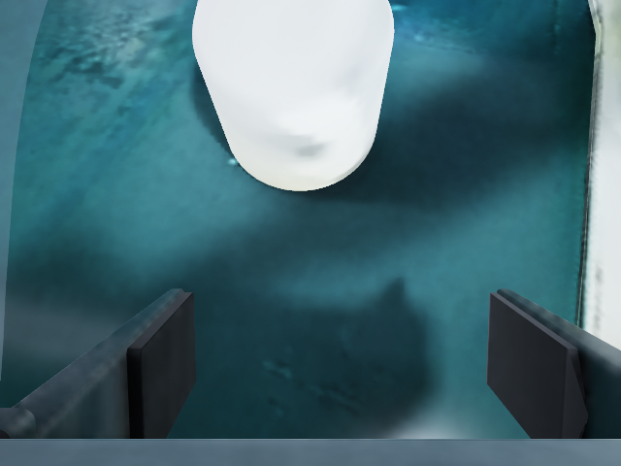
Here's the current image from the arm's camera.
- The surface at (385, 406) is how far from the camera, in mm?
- about 240 millimetres
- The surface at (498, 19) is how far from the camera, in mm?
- about 293 millimetres
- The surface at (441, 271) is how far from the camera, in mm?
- about 256 millimetres
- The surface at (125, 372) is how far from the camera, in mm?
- about 112 millimetres
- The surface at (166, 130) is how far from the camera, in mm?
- about 274 millimetres
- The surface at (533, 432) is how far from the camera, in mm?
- about 131 millimetres
